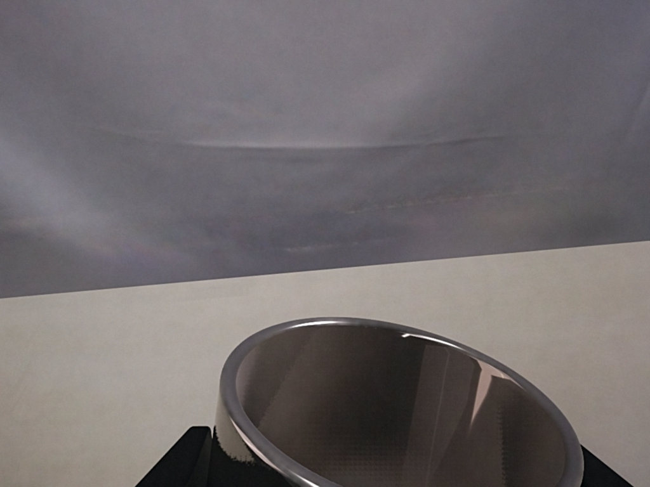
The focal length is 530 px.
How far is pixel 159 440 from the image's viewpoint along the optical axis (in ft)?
0.968

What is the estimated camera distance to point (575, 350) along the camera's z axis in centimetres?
28.8

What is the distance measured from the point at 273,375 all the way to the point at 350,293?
0.719 feet

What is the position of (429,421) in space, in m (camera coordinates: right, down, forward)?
(0.026, 0.045, 0.132)

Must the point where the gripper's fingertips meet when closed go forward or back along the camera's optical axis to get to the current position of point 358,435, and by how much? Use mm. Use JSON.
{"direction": "forward", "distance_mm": 23}

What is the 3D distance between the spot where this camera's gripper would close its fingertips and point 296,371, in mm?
23

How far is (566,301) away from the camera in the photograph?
0.308 meters

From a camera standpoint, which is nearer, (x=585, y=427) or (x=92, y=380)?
(x=585, y=427)

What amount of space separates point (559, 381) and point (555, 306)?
47mm

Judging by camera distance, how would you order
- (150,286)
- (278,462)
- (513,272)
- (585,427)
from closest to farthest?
(278,462) < (585,427) < (513,272) < (150,286)

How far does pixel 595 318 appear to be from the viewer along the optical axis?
0.298 metres

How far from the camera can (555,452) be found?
0.097 m

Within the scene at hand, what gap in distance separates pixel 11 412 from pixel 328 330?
0.288 m

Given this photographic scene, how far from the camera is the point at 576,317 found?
30.1cm

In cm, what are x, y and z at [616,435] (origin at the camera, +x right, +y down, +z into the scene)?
(14.3, 9.4, 25.7)

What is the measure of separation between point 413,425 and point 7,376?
1.020 ft

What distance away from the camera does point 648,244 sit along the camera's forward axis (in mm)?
324

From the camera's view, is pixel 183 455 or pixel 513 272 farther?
pixel 513 272

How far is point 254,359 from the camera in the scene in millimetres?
111

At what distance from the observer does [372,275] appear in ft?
1.129

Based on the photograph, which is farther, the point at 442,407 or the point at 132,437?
the point at 132,437

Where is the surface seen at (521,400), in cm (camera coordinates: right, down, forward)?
(4.2, 3.4, 11.2)

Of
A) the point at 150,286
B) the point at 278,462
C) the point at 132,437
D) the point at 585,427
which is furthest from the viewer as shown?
the point at 150,286

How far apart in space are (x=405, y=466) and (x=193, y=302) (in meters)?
0.246

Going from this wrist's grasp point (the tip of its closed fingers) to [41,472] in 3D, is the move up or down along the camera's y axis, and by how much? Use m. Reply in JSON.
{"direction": "down", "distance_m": 0.085}

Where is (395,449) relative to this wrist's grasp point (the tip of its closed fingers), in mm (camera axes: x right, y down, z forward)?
(10, 10, 22)

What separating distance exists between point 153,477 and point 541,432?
7.5 centimetres
